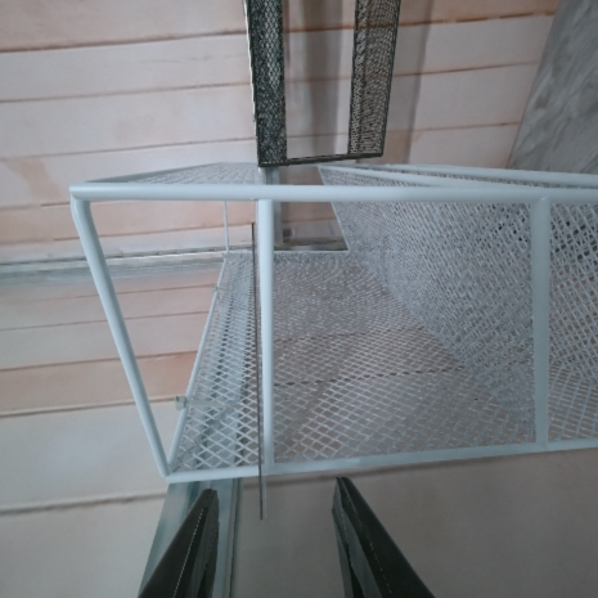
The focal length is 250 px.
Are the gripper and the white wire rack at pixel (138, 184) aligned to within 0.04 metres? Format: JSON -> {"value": false}
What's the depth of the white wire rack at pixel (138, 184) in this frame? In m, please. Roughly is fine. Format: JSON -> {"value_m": 0.06}
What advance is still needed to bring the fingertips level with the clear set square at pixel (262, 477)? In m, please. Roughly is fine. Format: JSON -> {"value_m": 0.02}
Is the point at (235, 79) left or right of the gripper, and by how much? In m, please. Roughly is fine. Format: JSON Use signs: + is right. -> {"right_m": -0.04}
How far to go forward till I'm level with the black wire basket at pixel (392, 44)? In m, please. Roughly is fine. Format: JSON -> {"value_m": 0.21}
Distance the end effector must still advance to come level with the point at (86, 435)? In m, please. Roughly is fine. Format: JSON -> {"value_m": 0.09}
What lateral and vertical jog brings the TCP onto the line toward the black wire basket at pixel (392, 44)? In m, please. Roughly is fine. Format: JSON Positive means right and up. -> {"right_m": 0.11, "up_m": 0.23}
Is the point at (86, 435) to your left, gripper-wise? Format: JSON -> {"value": true}
